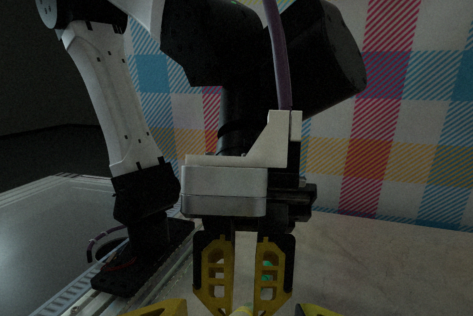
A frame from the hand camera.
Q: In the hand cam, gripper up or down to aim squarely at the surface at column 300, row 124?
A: Up
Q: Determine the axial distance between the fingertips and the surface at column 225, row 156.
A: 0.065m
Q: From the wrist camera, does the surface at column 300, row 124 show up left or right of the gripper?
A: Right
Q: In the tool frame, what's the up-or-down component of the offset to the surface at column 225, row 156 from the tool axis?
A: 0.035m up
